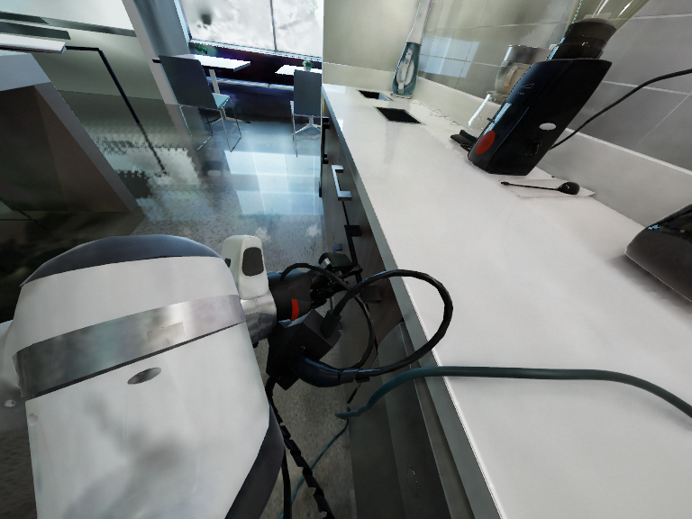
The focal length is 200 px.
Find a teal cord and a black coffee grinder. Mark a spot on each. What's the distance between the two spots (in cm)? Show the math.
Teal cord: pixel (687, 411), depth ≈ 17.4 cm
Black coffee grinder: pixel (546, 85), depth ≈ 42.4 cm
Gap across the image ≈ 50.5 cm
Depth gap = 42.4 − 17.4 = 25.0 cm
Straight-line distance = √(gap across the image² + depth gap²) = √(50.5² + 25.0²) = 56.3 cm
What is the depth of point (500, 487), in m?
0.143
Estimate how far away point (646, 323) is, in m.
0.257
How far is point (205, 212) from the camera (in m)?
1.675
